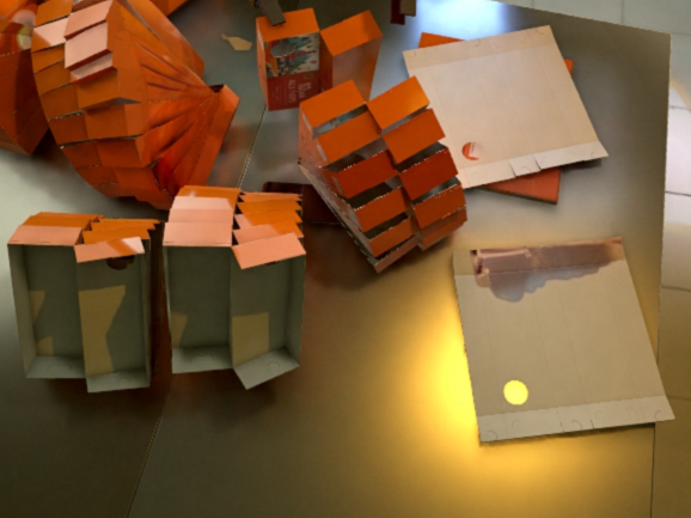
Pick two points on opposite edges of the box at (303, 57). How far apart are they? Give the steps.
Real span ≈ 20.1 cm
Edges: (258, 62), (378, 51)
Span in pixels = sqrt((378 - 258)^2 + (62 - 51)^2) = 121 px
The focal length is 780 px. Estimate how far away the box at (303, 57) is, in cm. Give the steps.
Distance from the camera = focal length * real span / span in pixels = 780 * 20.1 / 121 = 129.6 cm
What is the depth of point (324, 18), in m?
1.68
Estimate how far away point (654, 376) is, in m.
1.33
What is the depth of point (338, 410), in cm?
129.4
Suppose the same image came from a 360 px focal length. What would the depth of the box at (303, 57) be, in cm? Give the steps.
Distance from the camera = focal length * real span / span in pixels = 360 * 20.1 / 121 = 59.8 cm
